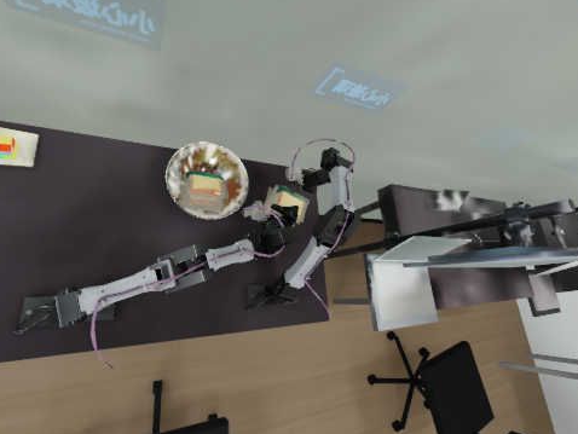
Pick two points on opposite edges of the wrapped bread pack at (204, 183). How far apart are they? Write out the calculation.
True size ≈ 15.3 cm
Edge pixels: (184, 181), (227, 187)
Size in the image = √((227 − 184)² + (187 − 181)²) = 43 px
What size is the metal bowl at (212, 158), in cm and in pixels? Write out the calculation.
True size ≈ 28.4 cm
Edge pixels: (165, 180), (249, 180)
Size in the image = 249 − 165 = 84 px
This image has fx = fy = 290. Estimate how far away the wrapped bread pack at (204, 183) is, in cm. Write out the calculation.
Depth = focal length × true size ÷ size in the image = 290 × 15.3 ÷ 43 = 103.2 cm
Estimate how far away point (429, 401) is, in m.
1.645
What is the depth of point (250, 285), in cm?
104.4
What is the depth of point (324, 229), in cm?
84.0
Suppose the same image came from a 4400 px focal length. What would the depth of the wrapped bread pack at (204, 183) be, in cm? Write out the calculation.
Depth = focal length × true size ÷ size in the image = 4400 × 15.3 ÷ 43 = 1565.6 cm
